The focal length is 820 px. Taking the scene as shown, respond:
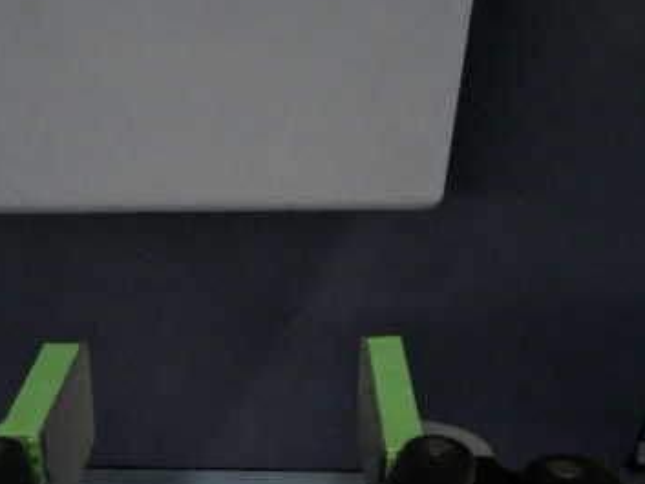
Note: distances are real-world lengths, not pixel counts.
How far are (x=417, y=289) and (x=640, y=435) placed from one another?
0.103 meters

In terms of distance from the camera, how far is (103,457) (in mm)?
263

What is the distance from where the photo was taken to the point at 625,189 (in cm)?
21.9

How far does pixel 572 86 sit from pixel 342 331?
0.092m

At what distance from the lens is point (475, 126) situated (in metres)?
0.205

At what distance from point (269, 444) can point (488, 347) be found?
3.02 inches

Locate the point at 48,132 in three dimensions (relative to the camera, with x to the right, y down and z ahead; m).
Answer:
(-0.054, -0.022, 0.157)

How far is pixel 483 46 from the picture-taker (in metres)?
0.193

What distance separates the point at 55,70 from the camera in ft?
0.490

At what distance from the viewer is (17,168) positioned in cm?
16.1

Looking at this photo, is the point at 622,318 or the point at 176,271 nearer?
the point at 176,271

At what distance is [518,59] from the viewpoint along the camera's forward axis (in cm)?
19.5

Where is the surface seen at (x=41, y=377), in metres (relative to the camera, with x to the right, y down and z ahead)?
(-0.054, 0.026, 0.154)

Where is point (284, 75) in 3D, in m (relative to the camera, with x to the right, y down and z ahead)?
(-0.007, -0.032, 0.154)

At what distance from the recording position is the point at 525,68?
7.75 inches

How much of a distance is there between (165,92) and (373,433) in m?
0.074

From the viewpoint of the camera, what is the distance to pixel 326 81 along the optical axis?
0.512 ft

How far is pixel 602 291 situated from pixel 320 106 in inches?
4.70

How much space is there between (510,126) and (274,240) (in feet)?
0.218
